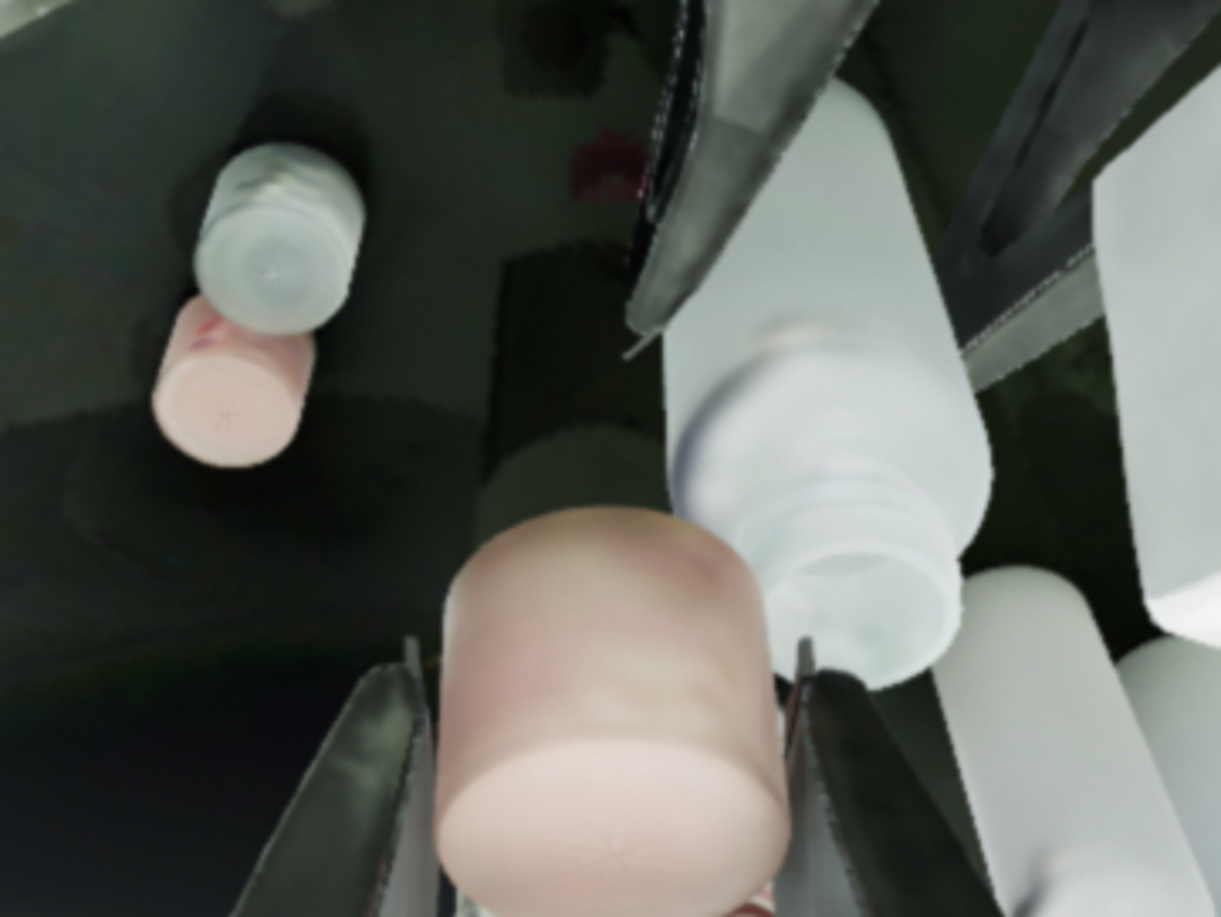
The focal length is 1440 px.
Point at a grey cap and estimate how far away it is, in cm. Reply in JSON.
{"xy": [258, 258], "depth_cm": 21.6}
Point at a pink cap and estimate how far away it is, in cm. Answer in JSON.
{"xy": [583, 766], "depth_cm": 8.8}
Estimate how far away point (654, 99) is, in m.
0.223
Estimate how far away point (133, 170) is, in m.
0.230
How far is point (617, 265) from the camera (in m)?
0.241
